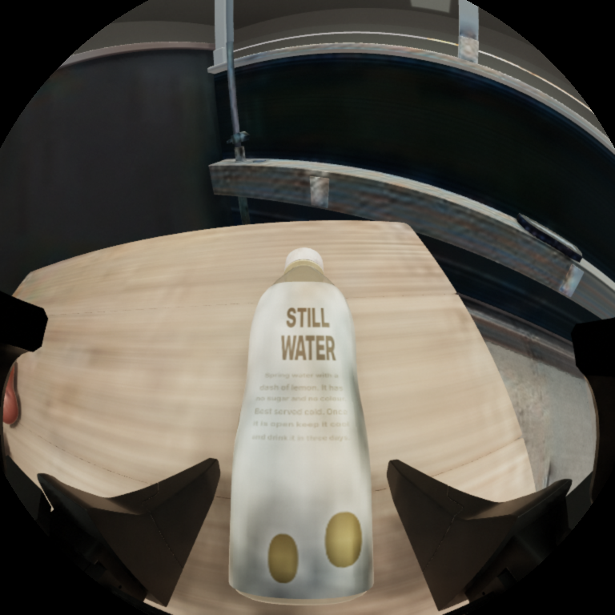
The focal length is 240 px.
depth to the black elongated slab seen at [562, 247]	34.6 centimeters
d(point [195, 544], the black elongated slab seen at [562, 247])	82.2 centimeters
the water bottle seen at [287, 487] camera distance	6.4 centimeters
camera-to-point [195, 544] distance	7.4 centimeters
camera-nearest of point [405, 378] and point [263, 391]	point [263, 391]
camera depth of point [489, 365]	15.2 centimeters
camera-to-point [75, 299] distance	20.8 centimeters
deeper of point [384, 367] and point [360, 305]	point [360, 305]
